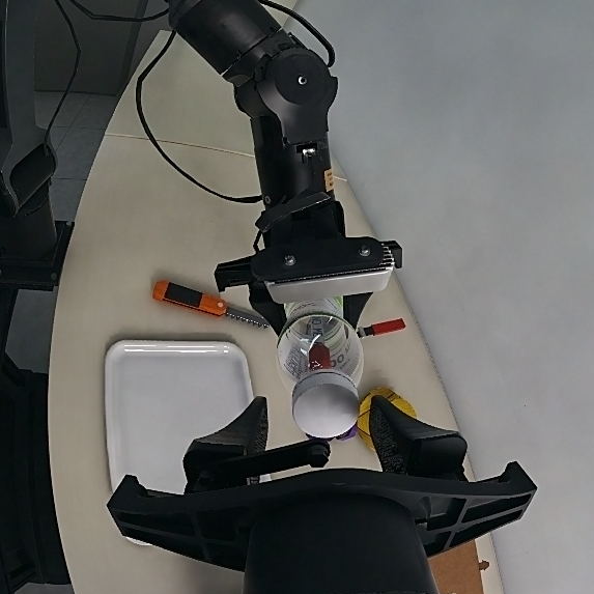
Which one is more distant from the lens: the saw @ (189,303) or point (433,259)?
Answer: point (433,259)
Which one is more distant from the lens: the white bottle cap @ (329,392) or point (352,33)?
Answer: point (352,33)
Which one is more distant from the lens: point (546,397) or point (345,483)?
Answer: point (546,397)
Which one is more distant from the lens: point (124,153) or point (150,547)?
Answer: point (124,153)
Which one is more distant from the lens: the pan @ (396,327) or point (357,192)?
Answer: point (357,192)
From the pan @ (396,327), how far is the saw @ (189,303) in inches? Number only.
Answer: 14.2
